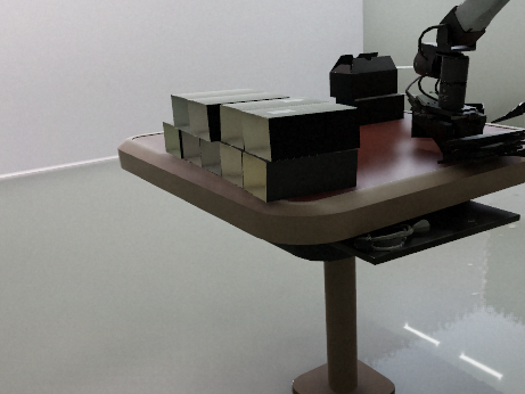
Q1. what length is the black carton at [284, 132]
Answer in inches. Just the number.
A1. 8.2

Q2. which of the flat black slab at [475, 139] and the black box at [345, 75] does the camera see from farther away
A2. black box

